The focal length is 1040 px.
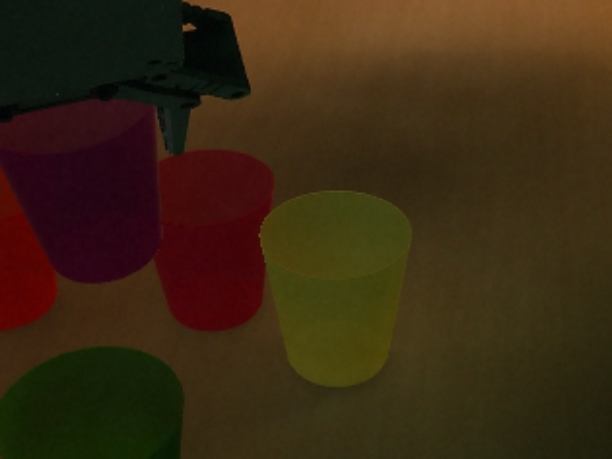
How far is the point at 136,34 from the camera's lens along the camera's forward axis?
0.320m

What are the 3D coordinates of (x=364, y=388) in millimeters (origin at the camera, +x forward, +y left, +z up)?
(551, -31, -84)

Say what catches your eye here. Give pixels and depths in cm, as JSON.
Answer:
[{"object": "yellow plastic cup", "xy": [339, 343], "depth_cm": 52.6}, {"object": "green plastic cup", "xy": [92, 411], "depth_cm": 47.4}]

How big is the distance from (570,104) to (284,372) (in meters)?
0.367

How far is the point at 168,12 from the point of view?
311 mm

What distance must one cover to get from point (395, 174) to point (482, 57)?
0.666ft

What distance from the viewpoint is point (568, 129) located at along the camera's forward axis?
2.523 ft

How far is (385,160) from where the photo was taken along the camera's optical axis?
741 mm

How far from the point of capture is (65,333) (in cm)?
59.5

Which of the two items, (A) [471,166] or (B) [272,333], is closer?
(B) [272,333]

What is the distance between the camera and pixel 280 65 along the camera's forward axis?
34.38 inches

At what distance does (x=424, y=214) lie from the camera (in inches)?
26.86

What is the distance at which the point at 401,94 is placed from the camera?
0.823 metres

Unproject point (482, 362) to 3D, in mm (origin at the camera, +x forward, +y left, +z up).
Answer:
(564, -96, -72)

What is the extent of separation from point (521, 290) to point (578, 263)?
0.046 metres

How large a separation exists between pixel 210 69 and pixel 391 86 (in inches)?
17.65

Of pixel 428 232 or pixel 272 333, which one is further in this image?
pixel 428 232
